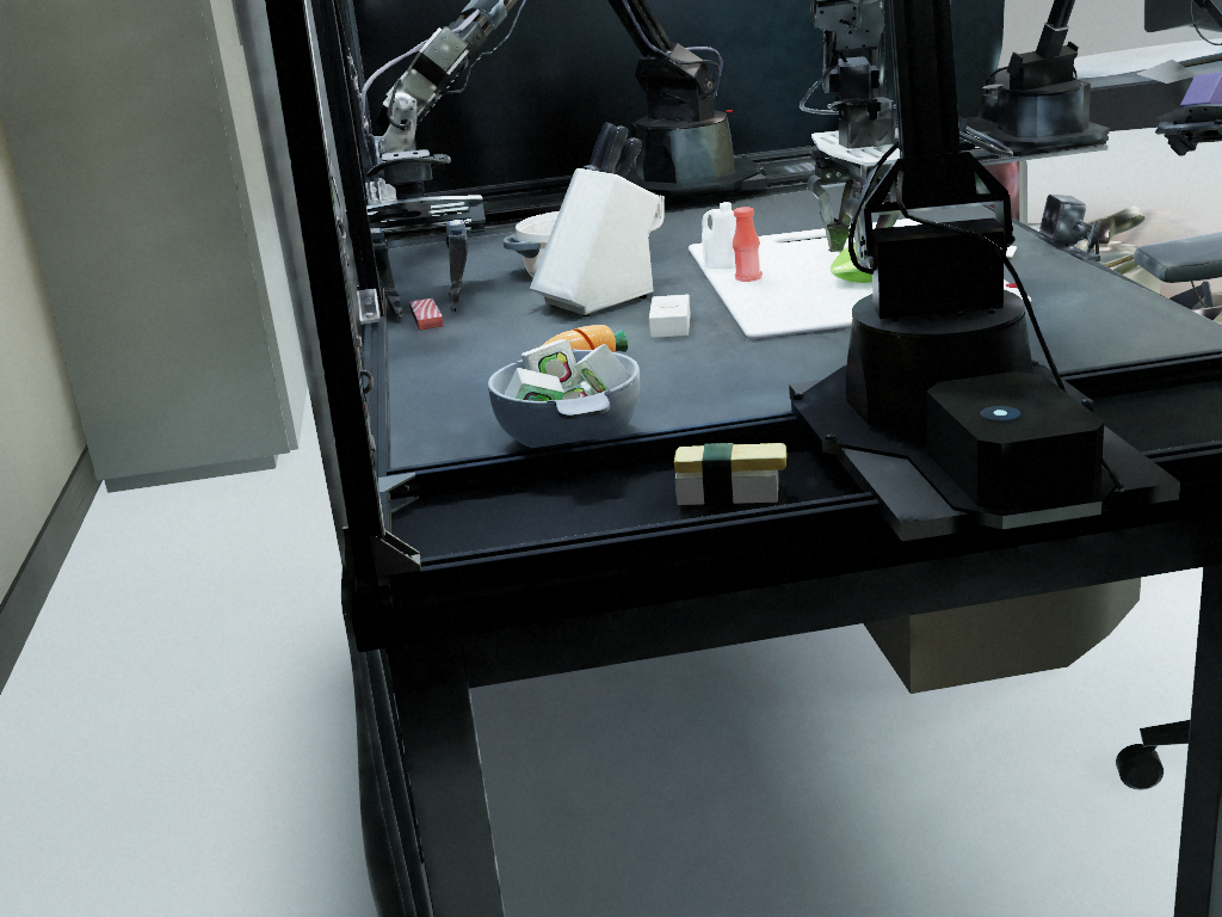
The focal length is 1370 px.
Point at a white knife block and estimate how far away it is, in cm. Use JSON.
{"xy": [594, 215], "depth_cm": 138.1}
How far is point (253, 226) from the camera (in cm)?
291.5
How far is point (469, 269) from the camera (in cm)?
162.7
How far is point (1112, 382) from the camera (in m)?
1.080
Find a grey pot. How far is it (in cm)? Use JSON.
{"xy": [536, 425], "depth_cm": 103.5}
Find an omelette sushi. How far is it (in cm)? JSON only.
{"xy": [711, 493], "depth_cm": 95.7}
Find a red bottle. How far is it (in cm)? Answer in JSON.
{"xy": [751, 271], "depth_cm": 143.9}
